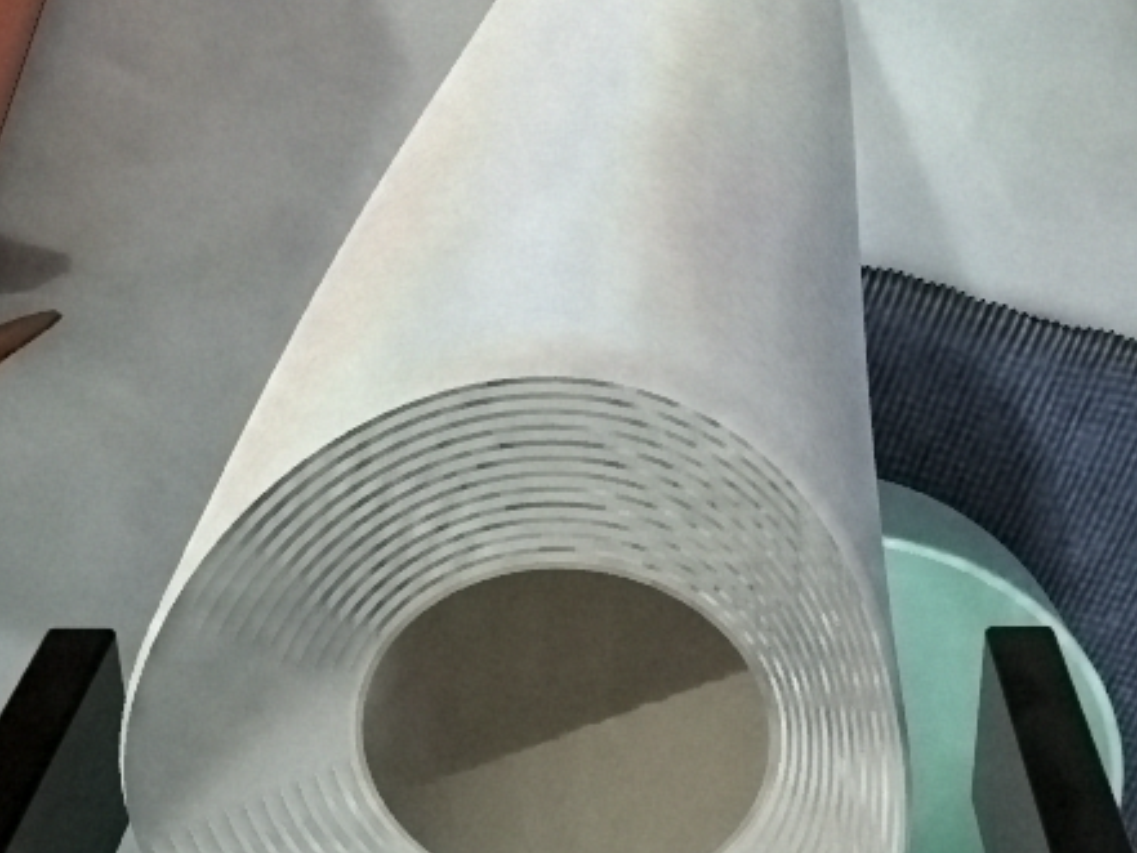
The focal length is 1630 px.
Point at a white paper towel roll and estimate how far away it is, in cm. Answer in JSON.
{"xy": [529, 764], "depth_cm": 17.8}
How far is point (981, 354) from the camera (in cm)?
43.4
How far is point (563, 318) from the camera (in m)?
0.15
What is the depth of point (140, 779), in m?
0.14
